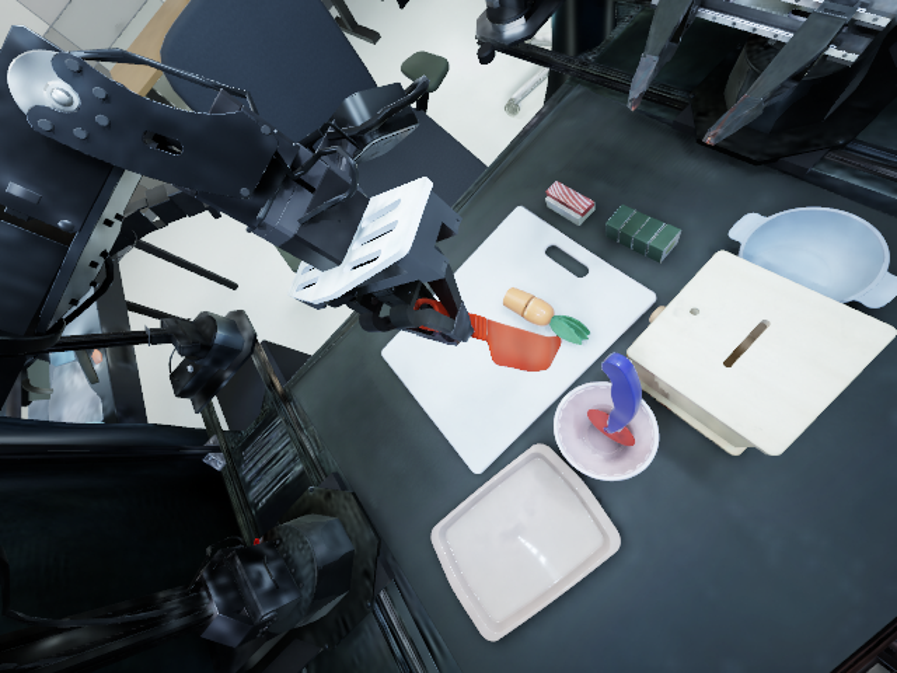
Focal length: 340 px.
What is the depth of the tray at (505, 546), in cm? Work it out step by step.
Real span ≈ 22.7 cm
Opposite edges: (453, 590), (588, 489)
Span in pixels = √((588 − 453)² + (590 − 489)²) = 169 px
Depth = focal length × real span ÷ span in pixels = 340 × 22.7 ÷ 169 = 45.7 cm
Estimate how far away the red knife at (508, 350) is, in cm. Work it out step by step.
Real span ≈ 4.0 cm
Opposite edges: (504, 367), (515, 327)
Span in pixels = √((515 − 504)² + (367 − 327)²) = 41 px
Depth = focal length × real span ÷ span in pixels = 340 × 4.0 ÷ 41 = 33.2 cm
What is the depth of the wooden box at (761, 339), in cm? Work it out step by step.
Real span ≈ 18.4 cm
Opposite edges: (696, 430), (801, 286)
Span in pixels = √((801 − 696)² + (430 − 286)²) = 178 px
Depth = focal length × real span ÷ span in pixels = 340 × 18.4 ÷ 178 = 35.1 cm
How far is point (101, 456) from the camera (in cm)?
53.5
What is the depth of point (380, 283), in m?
0.188
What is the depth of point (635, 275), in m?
0.496
